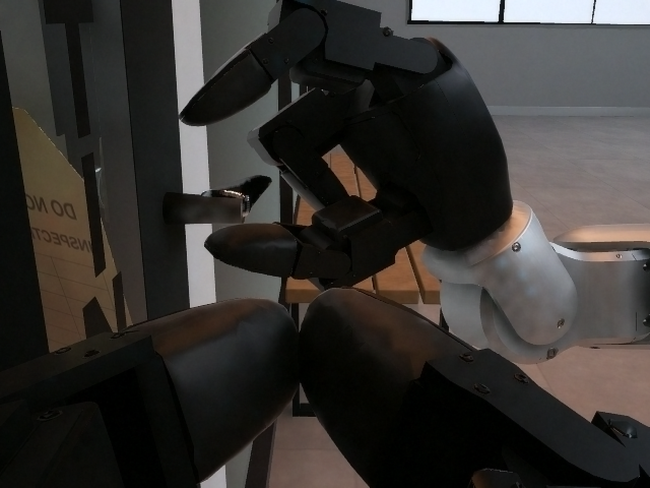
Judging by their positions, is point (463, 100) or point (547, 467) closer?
point (547, 467)

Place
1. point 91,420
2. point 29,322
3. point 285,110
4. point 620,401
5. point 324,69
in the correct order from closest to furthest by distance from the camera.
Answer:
1. point 91,420
2. point 29,322
3. point 324,69
4. point 285,110
5. point 620,401

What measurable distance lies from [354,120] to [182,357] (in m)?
0.201

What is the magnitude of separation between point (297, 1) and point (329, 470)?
148.5cm

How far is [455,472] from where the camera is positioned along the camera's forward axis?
8.8cm

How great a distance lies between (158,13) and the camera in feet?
0.568

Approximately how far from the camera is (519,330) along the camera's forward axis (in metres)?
0.275

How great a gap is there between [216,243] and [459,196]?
9.6cm

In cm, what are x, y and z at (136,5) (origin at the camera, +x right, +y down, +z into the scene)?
(-4.7, -5.9, 15.7)

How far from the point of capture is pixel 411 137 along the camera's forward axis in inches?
9.42

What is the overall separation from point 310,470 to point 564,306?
1.393m

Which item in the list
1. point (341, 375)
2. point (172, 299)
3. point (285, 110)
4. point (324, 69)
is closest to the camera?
point (341, 375)

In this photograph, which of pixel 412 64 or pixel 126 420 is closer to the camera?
pixel 126 420

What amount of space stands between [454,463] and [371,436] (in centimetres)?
1.2

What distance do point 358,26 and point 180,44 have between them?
29.0 centimetres

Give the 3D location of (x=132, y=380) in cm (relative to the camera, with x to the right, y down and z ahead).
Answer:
(-2.5, 1.8, 8.4)

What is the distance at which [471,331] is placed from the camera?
0.290m

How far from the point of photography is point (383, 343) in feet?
0.295

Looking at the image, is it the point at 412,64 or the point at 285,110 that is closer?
the point at 412,64

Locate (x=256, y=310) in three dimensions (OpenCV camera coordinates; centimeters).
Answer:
(-1.1, 1.1, 10.2)

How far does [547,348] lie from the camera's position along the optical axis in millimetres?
285

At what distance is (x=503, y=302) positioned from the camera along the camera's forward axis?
270 millimetres

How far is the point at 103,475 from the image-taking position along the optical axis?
6.9 centimetres
